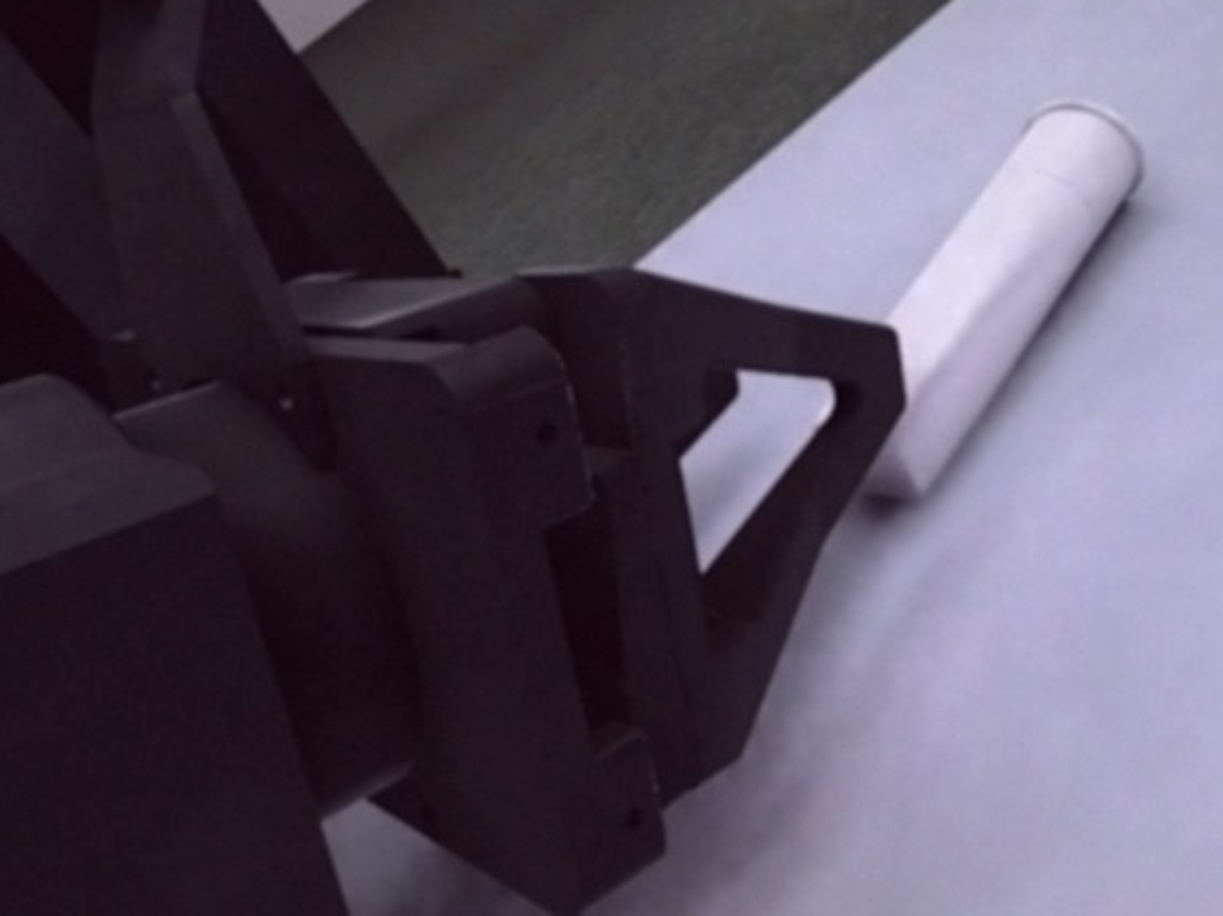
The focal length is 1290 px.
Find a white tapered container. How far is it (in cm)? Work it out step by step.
Pixel: (1082, 183)
Edges: (929, 261), (1033, 333)
Apparent size = √((1033 - 929)² + (333 - 261)²) = 126 px
Real size ≈ 2.4 cm
Depth = focal length × real size / apparent size = 1290 × 2.4 / 126 = 24.6 cm
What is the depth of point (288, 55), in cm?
45.9
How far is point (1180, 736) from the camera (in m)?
0.170
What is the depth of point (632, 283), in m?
0.147
